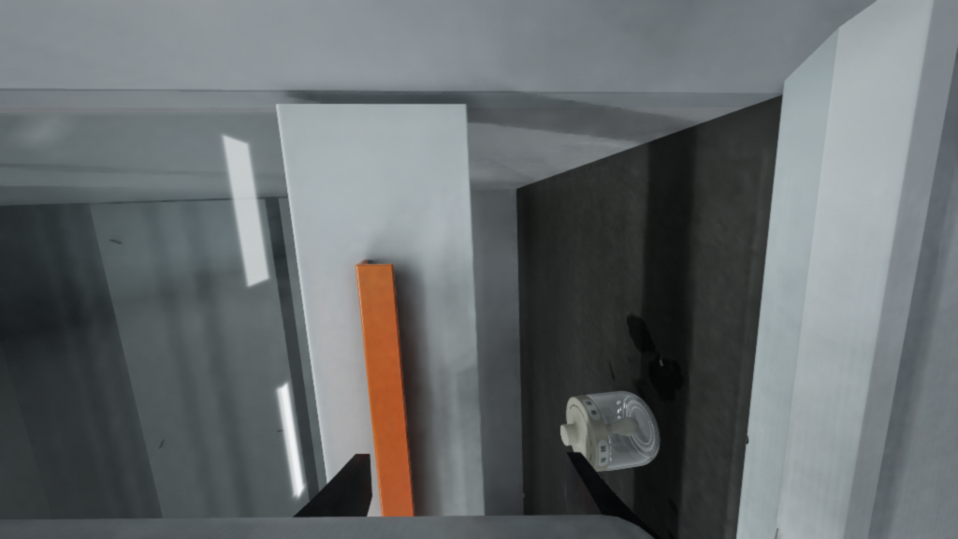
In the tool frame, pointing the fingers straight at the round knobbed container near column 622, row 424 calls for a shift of 6 in right and 5 in down.
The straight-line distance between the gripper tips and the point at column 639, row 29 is 9 in.
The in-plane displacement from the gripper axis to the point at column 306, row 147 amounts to 4 in left and 6 in up.
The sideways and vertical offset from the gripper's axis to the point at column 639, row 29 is 3 in right and 8 in up.
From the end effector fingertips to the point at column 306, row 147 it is 7 in.
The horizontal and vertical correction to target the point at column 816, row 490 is 9 in right and 3 in down.
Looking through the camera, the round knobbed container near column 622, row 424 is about 14 in away.
